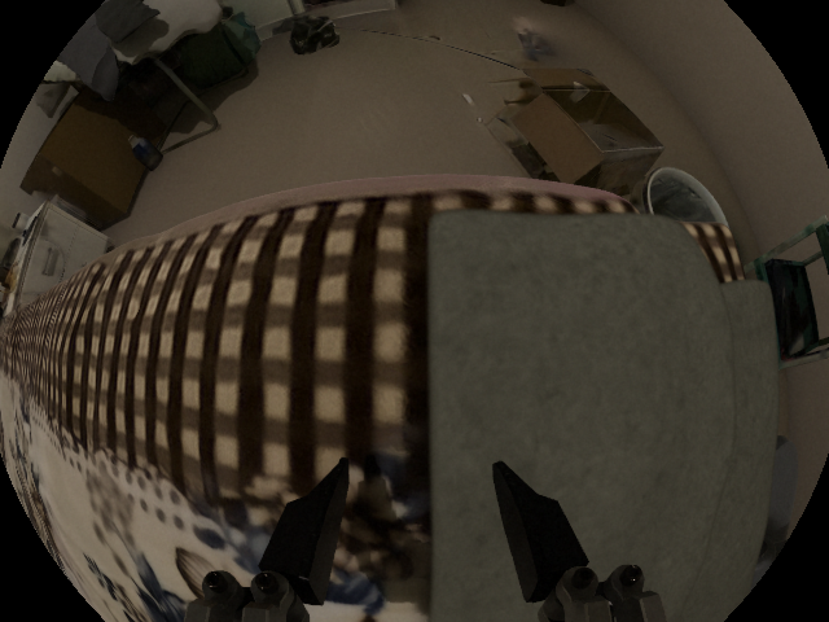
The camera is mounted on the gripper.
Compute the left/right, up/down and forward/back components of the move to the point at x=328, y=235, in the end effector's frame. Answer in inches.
Left by 2.1 inches; up by 3.7 inches; forward by 3.0 inches

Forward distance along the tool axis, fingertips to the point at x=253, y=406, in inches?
1.1 inches

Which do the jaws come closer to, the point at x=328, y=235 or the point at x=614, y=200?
The point at x=328, y=235

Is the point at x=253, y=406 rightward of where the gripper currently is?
Nope

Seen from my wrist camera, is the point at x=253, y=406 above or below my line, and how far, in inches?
Up by 0.3 inches

